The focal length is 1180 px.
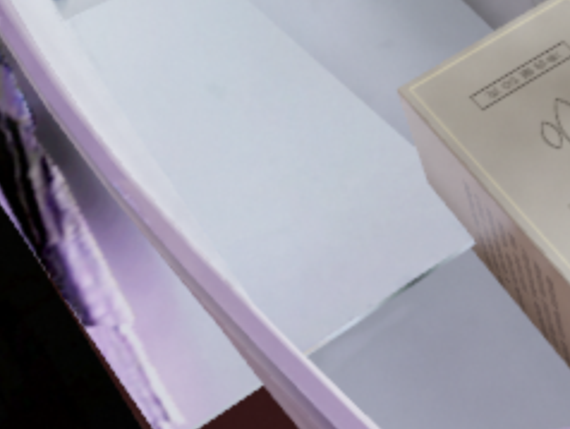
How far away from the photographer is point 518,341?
0.278 metres

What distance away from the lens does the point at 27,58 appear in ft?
0.613

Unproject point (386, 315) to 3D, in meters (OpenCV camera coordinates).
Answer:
(0.025, 0.025, 0.294)

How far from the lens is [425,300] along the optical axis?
29.3 cm

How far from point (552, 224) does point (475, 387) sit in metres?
0.052

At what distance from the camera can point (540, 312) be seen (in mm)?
265

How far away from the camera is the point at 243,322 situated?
14.1 centimetres

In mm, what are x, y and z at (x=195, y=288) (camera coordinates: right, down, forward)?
(-11, 9, 149)

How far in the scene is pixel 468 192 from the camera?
10.49 inches

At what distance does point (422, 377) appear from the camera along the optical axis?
281mm

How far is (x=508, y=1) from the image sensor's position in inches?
12.45

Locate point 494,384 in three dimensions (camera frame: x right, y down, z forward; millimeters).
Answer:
(49, 40, 273)

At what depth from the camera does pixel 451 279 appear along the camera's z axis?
295 millimetres
